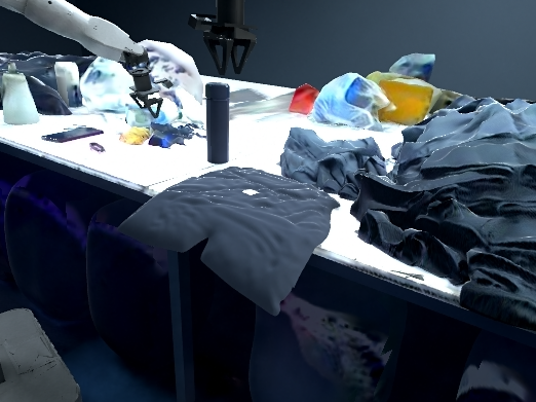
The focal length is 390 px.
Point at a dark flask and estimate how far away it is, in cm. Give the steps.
Location: (214, 101)
Endpoints: (217, 82), (217, 164)
Span in the image = 164 − 82 = 82 px
True span ≈ 22.8 cm
Distance from the camera = focal length × true span ÷ span in the image = 390 × 22.8 ÷ 82 = 108.4 cm
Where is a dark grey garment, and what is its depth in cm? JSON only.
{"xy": [267, 235], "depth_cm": 72.7}
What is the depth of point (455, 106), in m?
1.283
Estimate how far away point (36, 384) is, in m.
1.014
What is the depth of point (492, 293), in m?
0.566
